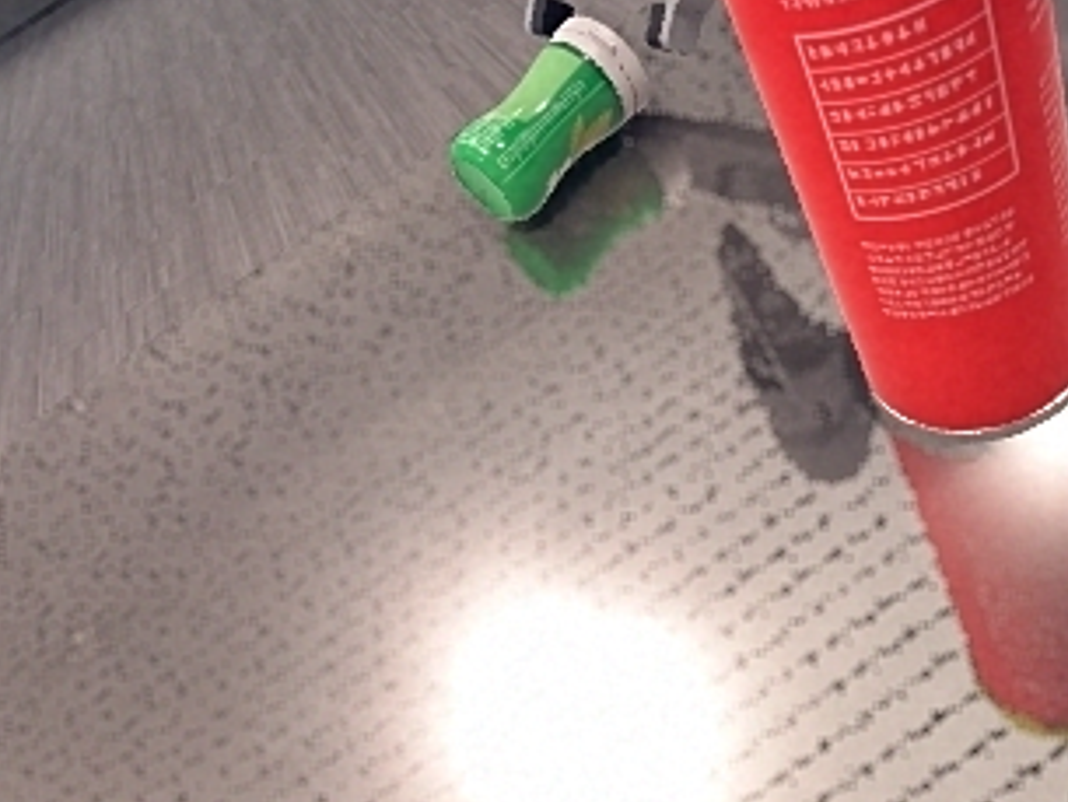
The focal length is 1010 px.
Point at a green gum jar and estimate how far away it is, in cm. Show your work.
Position in the image: (516, 141)
Edge pixels: (472, 196), (626, 42)
Size in the image = sqrt((626 - 472)^2 + (196 - 42)^2) = 218 px
Physical size ≈ 9.7 cm
Depth = focal length * physical size / size in the image = 1010 * 9.7 / 218 = 44.9 cm
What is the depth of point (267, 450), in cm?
43.6
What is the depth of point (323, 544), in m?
0.381
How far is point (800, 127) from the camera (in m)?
0.230
